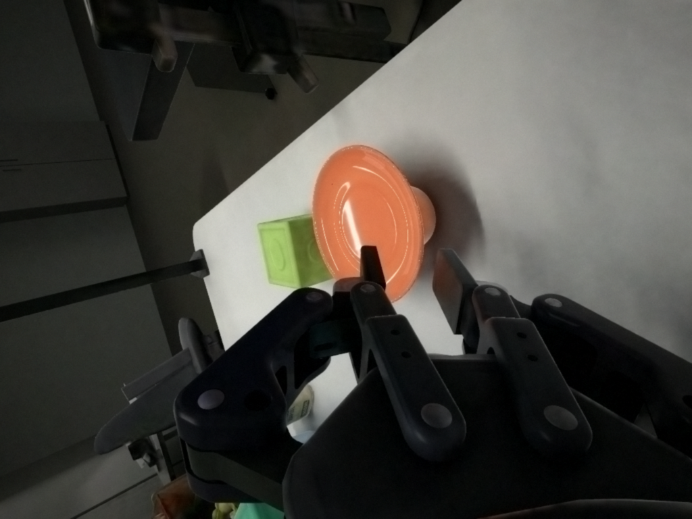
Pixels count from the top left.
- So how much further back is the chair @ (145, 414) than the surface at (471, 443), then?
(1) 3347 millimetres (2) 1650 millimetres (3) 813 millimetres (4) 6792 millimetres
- 2
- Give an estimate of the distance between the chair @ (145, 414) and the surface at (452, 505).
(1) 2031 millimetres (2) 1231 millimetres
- 1
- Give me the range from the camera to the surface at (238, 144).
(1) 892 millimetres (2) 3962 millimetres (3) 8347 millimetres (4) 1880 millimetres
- 4
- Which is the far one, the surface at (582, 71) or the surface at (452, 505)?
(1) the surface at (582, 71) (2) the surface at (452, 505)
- 1
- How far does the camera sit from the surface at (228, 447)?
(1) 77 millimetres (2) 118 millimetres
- 1
